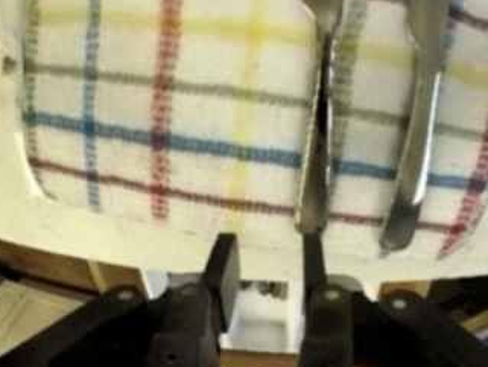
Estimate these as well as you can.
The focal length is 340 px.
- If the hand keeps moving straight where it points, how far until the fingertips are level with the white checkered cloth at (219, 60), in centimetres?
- 3.1 centimetres or so.
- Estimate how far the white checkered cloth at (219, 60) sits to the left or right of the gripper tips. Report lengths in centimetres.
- I'd say 2.4 centimetres left.
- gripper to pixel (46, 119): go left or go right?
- Left for pixel (46, 119).
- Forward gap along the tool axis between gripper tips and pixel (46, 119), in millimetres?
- Looks like 36 millimetres.
